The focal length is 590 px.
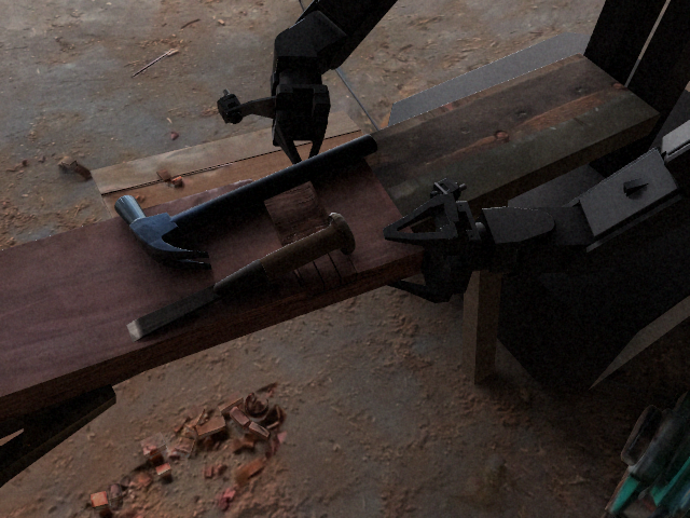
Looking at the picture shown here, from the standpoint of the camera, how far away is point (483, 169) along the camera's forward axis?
2.624ft

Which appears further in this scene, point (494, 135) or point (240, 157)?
point (240, 157)

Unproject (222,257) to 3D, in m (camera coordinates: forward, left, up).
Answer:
(0.640, 0.133, 0.002)

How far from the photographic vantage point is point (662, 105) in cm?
93.4

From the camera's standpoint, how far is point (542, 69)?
0.940m

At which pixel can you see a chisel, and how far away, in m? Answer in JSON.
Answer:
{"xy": [333, 232], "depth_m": 0.621}

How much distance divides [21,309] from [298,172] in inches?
12.81

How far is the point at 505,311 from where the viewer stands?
1024mm

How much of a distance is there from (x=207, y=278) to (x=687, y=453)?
0.793 meters

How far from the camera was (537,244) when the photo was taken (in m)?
0.665

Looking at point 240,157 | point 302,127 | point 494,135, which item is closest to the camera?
point 302,127

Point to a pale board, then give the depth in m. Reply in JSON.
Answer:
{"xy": [188, 165], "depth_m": 1.223}

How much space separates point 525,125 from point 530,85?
97 mm

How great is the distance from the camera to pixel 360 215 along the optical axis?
2.242ft

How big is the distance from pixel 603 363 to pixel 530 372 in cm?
13.1

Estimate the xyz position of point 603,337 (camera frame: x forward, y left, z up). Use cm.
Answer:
(89.1, -39.0, -11.8)

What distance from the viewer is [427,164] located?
0.802 meters

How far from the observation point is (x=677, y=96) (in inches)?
37.20

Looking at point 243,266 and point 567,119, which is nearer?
point 243,266
